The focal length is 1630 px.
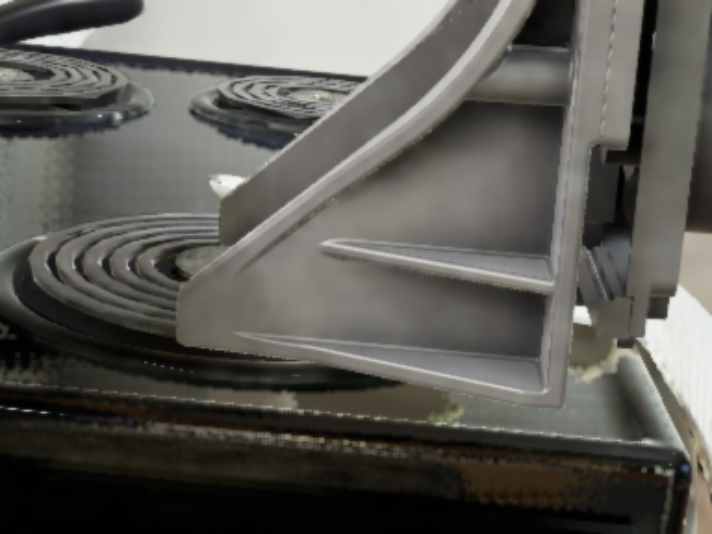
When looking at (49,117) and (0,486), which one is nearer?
(0,486)

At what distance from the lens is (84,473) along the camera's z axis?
1.866ft

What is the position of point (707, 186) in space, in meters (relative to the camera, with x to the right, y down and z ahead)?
(0.073, -0.017, 0.339)

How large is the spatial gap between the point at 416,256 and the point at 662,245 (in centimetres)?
5.2

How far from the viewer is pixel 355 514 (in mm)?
565

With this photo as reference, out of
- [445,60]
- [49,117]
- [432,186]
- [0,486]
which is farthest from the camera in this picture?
[49,117]

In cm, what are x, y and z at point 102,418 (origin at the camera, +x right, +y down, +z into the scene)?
(-8.8, 5.2, 56.6)

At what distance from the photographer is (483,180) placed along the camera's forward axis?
320 mm

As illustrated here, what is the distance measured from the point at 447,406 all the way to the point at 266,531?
0.09m

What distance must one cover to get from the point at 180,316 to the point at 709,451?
417mm

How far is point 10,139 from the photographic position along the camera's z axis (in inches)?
38.37

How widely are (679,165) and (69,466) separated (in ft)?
1.01

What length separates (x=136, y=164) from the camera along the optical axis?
94.5cm

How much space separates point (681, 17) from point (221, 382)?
0.33 m

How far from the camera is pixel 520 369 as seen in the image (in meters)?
0.32

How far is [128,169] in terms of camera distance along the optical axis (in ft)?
3.05

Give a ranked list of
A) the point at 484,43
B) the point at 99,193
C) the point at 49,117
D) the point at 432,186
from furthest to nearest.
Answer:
the point at 49,117
the point at 99,193
the point at 432,186
the point at 484,43

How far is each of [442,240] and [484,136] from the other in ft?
0.07

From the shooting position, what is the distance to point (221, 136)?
1.04 meters

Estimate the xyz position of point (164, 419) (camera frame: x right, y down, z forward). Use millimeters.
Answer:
(-67, 53, 567)

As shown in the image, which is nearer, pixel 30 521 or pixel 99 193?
pixel 30 521

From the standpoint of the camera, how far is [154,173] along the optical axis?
92.8 cm

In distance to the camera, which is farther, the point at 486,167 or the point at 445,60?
the point at 445,60
